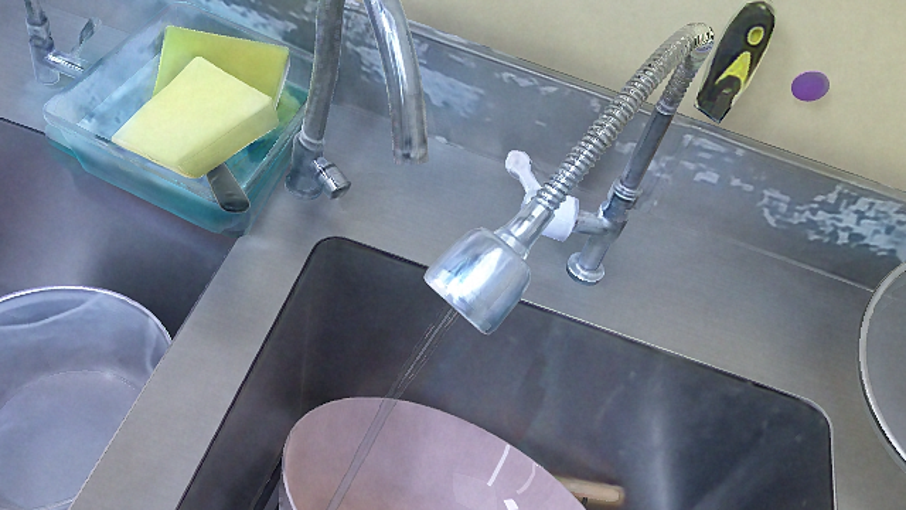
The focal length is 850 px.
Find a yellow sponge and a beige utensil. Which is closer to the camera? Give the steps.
Yellow sponge: pixel (214, 102), depth ≈ 67.9 cm
Beige utensil: pixel (612, 496), depth ≈ 85.6 cm
Compare the depths: 67.9 < 85.6
Closer to the camera: yellow sponge
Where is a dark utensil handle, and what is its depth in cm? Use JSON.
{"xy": [224, 191], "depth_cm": 61.2}
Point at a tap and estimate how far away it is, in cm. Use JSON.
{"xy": [50, 71], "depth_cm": 75.2}
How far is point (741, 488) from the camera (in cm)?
81.5
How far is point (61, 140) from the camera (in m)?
0.717
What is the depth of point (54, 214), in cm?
80.0
